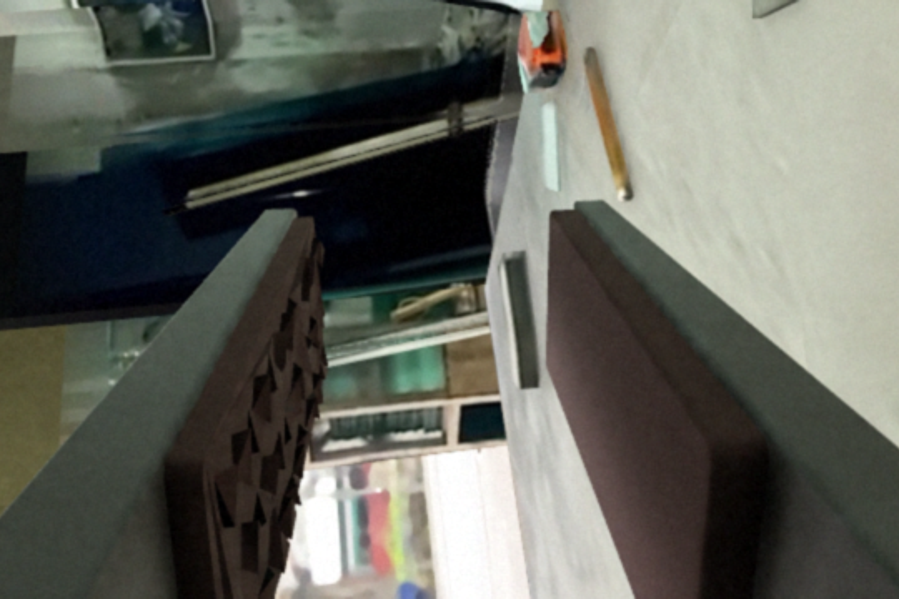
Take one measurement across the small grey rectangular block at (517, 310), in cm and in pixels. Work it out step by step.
Physical size ≈ 17.5 cm
Opposite edges: (510, 251), (527, 389)
Size in pixels = √((527 - 510)² + (389 - 251)²) = 139 px
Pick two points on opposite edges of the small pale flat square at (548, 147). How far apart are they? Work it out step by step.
Physical size ≈ 8.8 cm
Opposite edges: (546, 103), (551, 189)
Size in pixels = √((551 - 546)² + (189 - 103)²) = 86 px
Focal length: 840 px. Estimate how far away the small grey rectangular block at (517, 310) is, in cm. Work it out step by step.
Distance from the camera = focal length × physical size / size in pixels = 840 × 17.5 / 139 = 105.8 cm
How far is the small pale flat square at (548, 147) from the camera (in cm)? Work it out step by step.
Distance from the camera = focal length × physical size / size in pixels = 840 × 8.8 / 86 = 86.0 cm
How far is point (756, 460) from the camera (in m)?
0.044
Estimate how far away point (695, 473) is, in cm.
4.7
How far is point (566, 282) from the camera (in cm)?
8.4
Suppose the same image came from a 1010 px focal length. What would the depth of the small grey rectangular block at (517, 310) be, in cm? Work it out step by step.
Distance from the camera = focal length × physical size / size in pixels = 1010 × 17.5 / 139 = 127.2 cm
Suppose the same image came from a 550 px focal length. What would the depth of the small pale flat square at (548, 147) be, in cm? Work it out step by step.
Distance from the camera = focal length × physical size / size in pixels = 550 × 8.8 / 86 = 56.3 cm
